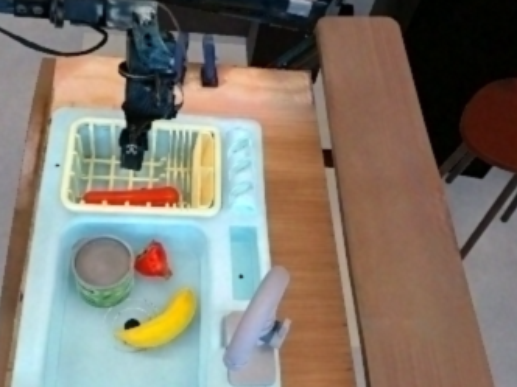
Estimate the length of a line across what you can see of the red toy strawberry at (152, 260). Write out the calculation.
Real size ≈ 4.6 cm
Edges: (141, 249), (169, 277)
Size in pixels = √((169 - 141)² + (277 - 249)²) = 40 px
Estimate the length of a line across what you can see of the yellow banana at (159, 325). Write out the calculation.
Real size ≈ 8.2 cm
Edges: (131, 343), (196, 302)
Size in pixels = √((196 - 131)² + (343 - 302)²) = 77 px
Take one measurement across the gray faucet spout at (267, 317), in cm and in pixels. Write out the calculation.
Real size ≈ 8.6 cm
Edges: (242, 369), (289, 275)
Size in pixels = √((289 - 242)² + (369 - 275)²) = 105 px
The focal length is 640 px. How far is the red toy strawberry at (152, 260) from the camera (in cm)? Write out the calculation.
Distance = focal length · real size / size in pixels = 640 · 4.6 / 40 = 73.6 cm
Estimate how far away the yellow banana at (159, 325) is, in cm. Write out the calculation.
Distance = focal length · real size / size in pixels = 640 · 8.2 / 77 = 68.2 cm
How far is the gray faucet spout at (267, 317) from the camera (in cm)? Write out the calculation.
Distance = focal length · real size / size in pixels = 640 · 8.6 / 105 = 52.4 cm
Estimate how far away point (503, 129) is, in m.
1.45
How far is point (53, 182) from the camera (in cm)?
73.4
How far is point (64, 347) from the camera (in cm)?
69.3
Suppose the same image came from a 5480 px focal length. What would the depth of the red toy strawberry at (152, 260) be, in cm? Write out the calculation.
Distance = focal length · real size / size in pixels = 5480 · 4.6 / 40 = 630.2 cm
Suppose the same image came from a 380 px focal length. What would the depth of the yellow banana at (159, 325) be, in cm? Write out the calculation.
Distance = focal length · real size / size in pixels = 380 · 8.2 / 77 = 40.5 cm
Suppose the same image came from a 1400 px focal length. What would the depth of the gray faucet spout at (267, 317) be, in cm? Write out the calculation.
Distance = focal length · real size / size in pixels = 1400 · 8.6 / 105 = 114.7 cm
